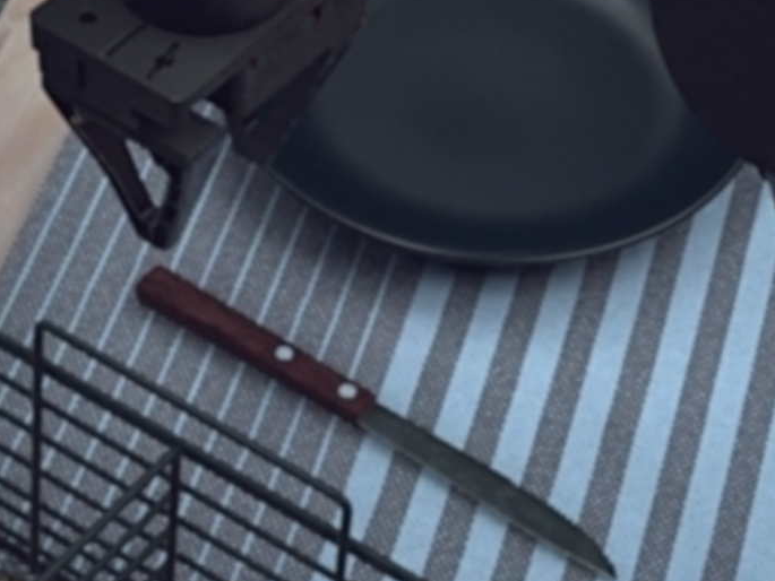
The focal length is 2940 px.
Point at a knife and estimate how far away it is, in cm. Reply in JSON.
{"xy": [342, 395], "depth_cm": 101.9}
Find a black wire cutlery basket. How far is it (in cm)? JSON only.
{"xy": [190, 450], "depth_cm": 85.0}
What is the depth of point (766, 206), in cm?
111.1
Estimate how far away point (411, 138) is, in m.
1.112
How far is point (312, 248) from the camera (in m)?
1.083
